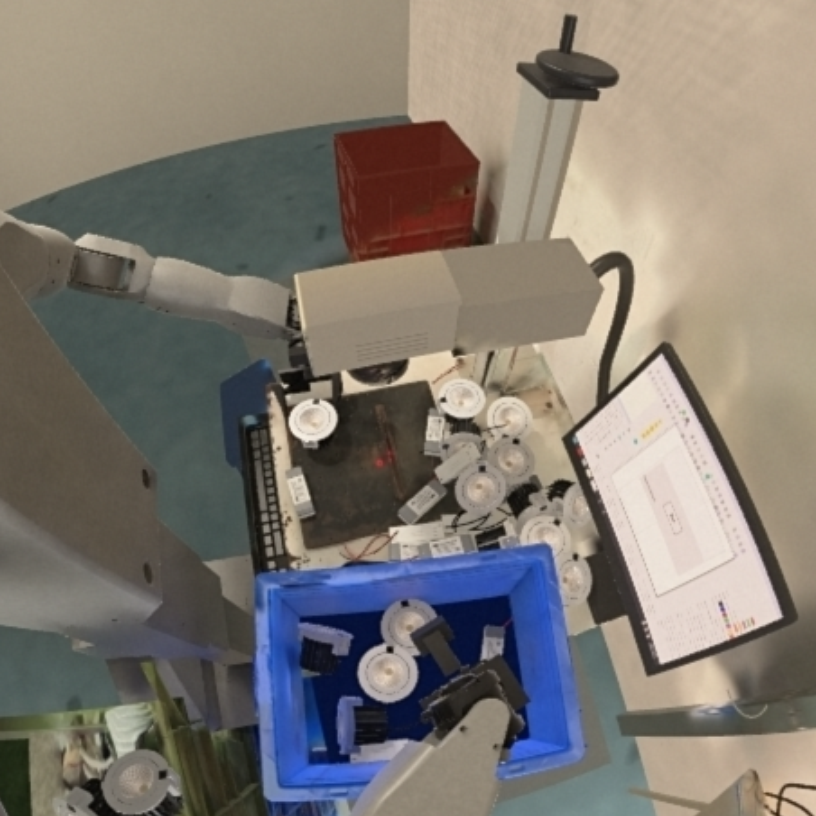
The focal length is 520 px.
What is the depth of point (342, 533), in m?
0.885
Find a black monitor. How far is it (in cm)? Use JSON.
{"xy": [728, 596], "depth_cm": 55.8}
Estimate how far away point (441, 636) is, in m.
0.516
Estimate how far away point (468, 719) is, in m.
0.345
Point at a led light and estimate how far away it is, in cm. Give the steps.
Location: (506, 412)
Endpoints: (487, 419), (532, 419)
Span in pixels = 532 − 487 = 45 px
Actual span ≈ 8.4 cm
Distance from the camera = focal length × actual span / span in pixels = 520 × 8.4 / 45 = 97.1 cm
